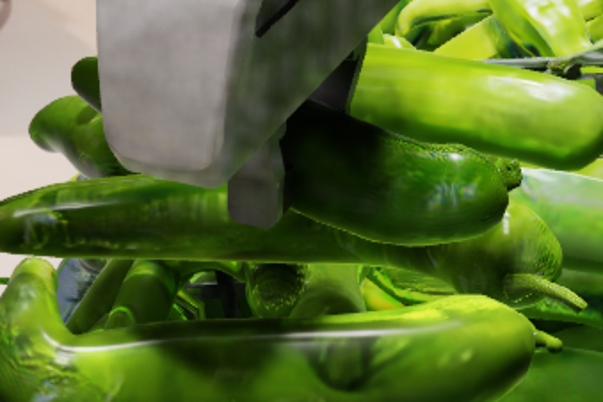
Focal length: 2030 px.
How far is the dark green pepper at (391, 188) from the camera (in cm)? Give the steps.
Actual span ≈ 3.6 cm
Edge pixels: (376, 241), (407, 137)
Span in pixels = √((407 − 376)² + (241 − 137)²) = 109 px
Depth = focal length × actual span ÷ span in pixels = 2030 × 3.6 ÷ 109 = 67.0 cm
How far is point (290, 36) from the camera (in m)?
0.612
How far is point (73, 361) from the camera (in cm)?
62.2
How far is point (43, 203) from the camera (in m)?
0.746
